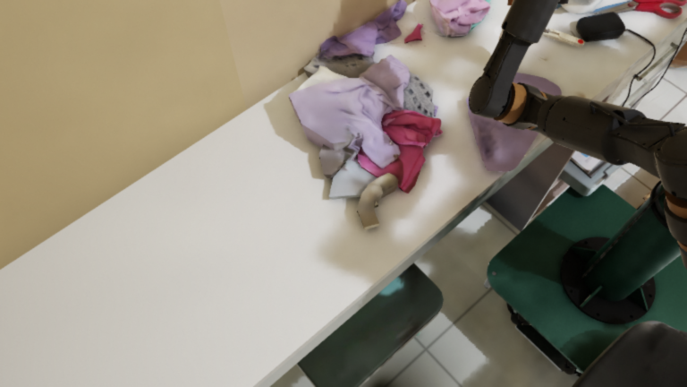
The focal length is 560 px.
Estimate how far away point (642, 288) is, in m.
1.504
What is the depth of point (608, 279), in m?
1.409
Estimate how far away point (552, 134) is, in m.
0.793
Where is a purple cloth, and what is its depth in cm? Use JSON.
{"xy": [366, 33], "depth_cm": 119.0}
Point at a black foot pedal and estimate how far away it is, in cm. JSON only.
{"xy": [611, 25], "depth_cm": 120.5}
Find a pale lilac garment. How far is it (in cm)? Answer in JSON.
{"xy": [325, 114], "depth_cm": 103.9}
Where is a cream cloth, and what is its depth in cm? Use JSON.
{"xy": [320, 73], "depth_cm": 108.4}
